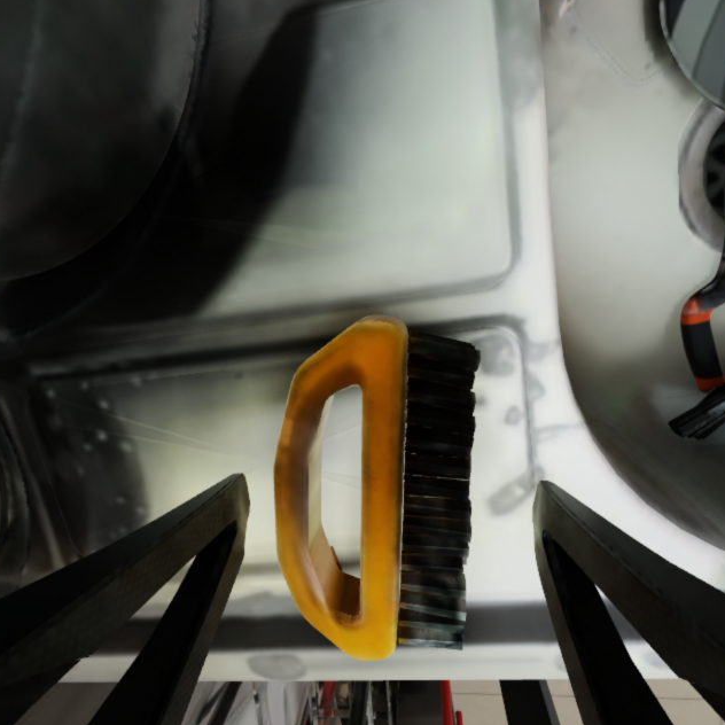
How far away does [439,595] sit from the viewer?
11.7 centimetres

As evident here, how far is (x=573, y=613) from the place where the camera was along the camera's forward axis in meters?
0.075

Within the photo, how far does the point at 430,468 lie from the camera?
0.101 meters

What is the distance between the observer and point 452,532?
4.15 inches

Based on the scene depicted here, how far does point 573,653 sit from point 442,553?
0.042 m

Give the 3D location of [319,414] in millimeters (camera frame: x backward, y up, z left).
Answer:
(-102, -15, 11)

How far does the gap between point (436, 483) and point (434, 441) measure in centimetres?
1.4

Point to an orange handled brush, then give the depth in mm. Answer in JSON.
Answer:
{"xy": [423, 571], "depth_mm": 112}

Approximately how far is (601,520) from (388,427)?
0.181 feet

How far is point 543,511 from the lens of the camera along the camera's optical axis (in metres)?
0.086

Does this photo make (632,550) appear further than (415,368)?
No

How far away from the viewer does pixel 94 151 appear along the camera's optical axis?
8.1 cm

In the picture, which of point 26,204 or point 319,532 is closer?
point 26,204

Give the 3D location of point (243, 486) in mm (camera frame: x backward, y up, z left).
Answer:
(-102, -35, 32)

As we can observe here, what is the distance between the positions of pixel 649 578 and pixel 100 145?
14.3cm

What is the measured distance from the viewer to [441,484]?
0.337 feet

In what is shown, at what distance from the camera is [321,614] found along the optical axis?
12.1 centimetres

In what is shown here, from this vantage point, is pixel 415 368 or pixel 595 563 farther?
pixel 415 368
